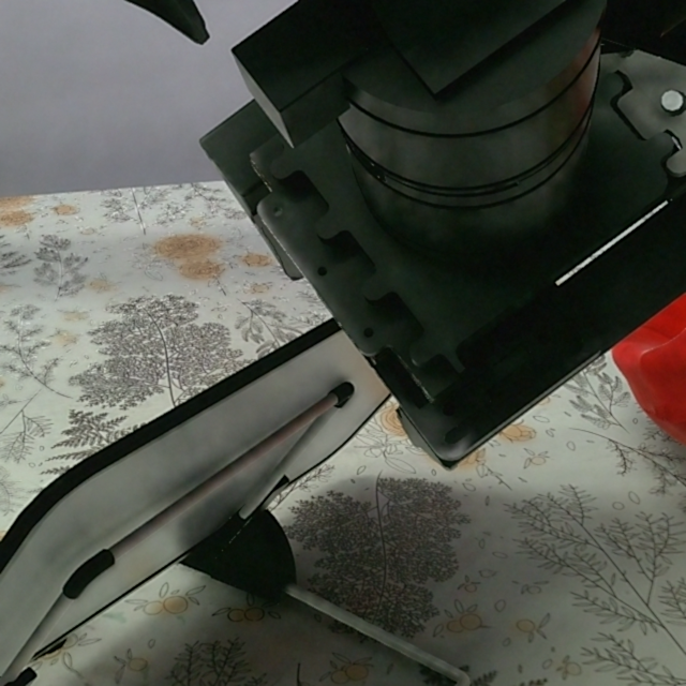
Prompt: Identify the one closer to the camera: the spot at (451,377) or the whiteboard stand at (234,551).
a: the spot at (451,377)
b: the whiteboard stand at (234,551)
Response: a

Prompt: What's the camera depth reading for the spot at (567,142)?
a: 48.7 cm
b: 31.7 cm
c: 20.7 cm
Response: b

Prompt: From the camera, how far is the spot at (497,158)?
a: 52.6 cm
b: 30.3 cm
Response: b

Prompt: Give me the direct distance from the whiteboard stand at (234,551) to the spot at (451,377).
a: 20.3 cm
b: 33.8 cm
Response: b

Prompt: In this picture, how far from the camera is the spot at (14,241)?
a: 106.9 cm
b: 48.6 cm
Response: a

